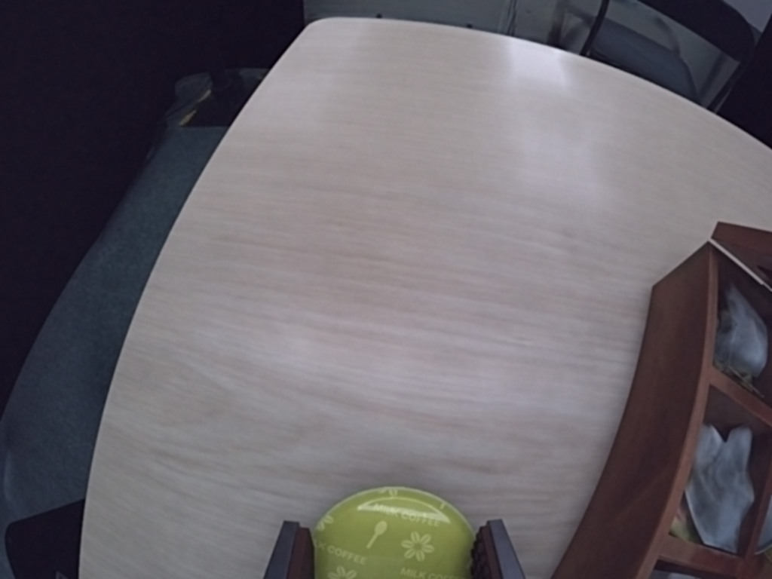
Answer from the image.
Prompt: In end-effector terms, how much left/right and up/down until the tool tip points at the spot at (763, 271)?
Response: right by 6 inches and up by 3 inches

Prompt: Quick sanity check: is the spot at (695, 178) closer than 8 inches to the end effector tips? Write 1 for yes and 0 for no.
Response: 0

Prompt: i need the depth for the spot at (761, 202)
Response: approx. 8 inches

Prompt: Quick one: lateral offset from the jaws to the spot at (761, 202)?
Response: right by 14 inches

